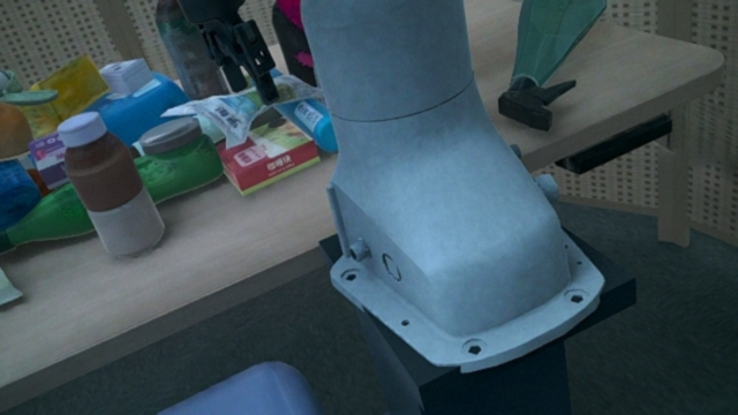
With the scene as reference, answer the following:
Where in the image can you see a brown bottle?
(104, 159)

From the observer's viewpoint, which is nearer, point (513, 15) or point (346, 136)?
point (346, 136)

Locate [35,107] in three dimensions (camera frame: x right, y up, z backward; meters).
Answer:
(-0.418, 0.125, -0.809)

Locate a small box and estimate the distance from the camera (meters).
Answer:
(119, 82), 0.867 meters

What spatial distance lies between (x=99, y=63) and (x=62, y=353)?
4.731 feet

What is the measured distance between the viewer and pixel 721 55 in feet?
2.445

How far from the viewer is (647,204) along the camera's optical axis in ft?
5.020

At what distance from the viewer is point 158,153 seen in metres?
0.729

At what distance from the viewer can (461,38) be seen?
43.1cm

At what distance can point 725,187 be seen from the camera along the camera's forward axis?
135.0 centimetres

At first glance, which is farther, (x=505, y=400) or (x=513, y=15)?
(x=513, y=15)

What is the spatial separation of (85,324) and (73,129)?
0.182m

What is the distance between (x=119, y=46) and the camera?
1.799m

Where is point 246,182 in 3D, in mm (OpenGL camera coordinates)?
(-138, 28, -723)

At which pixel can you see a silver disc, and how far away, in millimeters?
[182,129], 726 millimeters

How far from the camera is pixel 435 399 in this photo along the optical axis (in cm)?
41.8

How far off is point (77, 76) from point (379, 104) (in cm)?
57.0

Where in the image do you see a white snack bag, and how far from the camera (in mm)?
(238, 107), 778 mm

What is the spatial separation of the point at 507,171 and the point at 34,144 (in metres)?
0.570

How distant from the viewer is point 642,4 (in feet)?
4.217

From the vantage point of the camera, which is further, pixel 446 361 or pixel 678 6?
pixel 678 6
